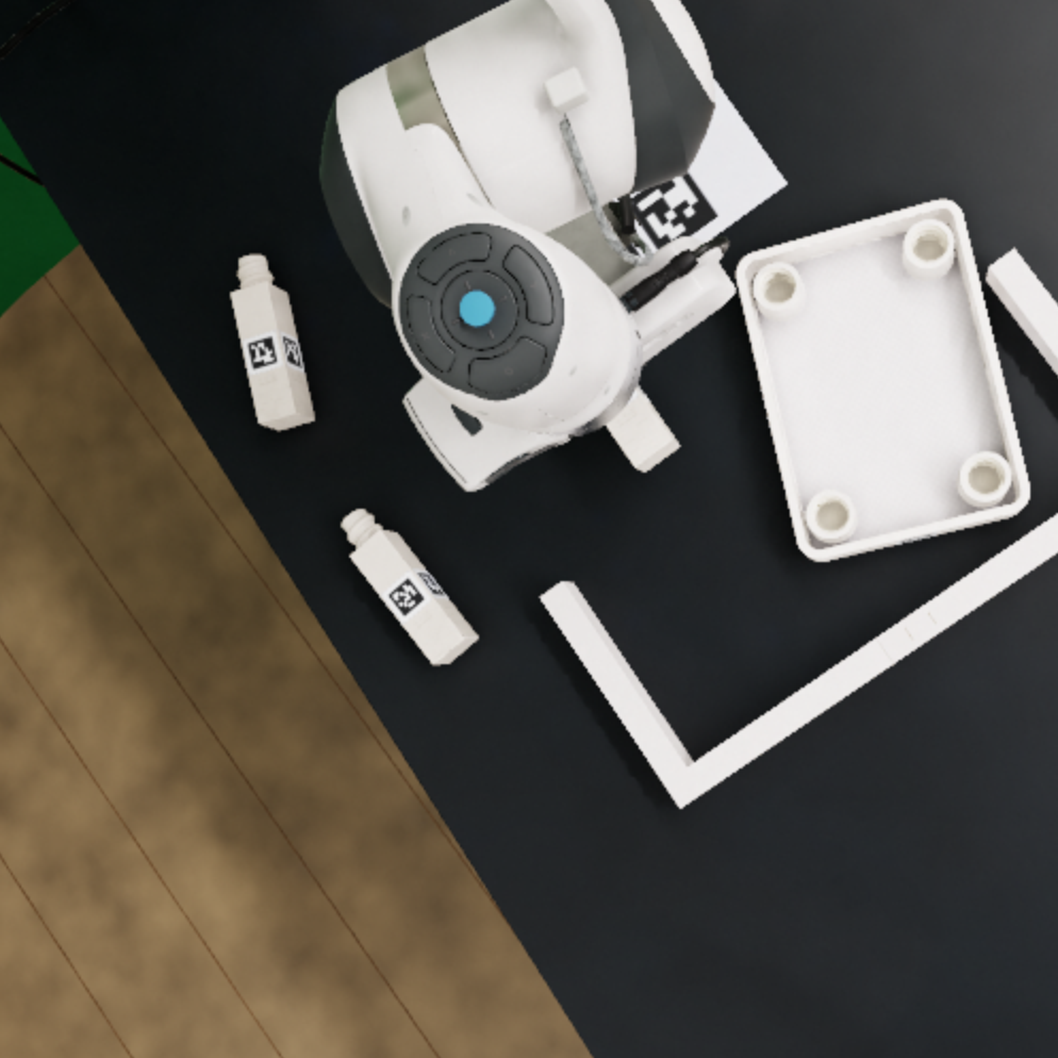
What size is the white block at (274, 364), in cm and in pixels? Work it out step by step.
True size ≈ 12.8 cm
Endpoints: (250, 255), (288, 427)
Size in pixels = √((288 − 250)² + (427 − 255)²) = 176 px
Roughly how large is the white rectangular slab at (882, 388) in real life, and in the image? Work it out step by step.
True size ≈ 21.2 cm
Endpoints: (843, 227), (919, 538)
Size in pixels = √((919 − 843)² + (538 − 227)²) = 320 px
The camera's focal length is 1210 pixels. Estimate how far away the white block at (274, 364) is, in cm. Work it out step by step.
Depth = focal length × true size / size in pixels = 1210 × 12.8 / 176 = 88.0 cm
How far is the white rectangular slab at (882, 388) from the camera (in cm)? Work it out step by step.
Depth = focal length × true size / size in pixels = 1210 × 21.2 / 320 = 80.2 cm
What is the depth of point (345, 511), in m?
0.89
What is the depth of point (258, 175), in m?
0.91
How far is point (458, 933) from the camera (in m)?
1.63
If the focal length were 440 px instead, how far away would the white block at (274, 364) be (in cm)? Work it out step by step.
Depth = focal length × true size / size in pixels = 440 × 12.8 / 176 = 32.0 cm
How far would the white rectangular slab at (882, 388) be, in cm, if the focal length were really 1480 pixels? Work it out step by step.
Depth = focal length × true size / size in pixels = 1480 × 21.2 / 320 = 98.0 cm
